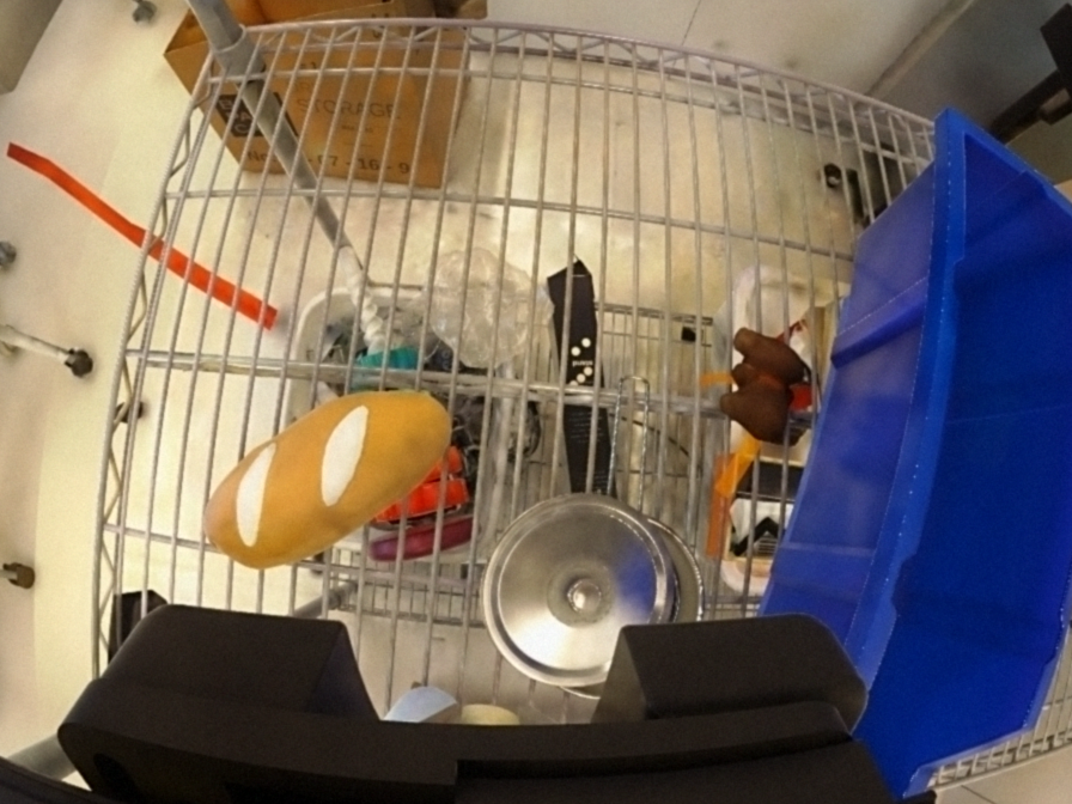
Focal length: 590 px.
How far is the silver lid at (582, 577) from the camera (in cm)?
29.1
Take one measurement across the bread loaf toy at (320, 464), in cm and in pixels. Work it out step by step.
Physical size ≈ 6.1 cm
Edges: (293, 423), (360, 527)
Size in the image = √((360 − 293)² + (527 − 423)²) = 124 px
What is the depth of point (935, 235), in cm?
20.7
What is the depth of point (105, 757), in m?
0.035
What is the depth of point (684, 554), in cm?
28.8
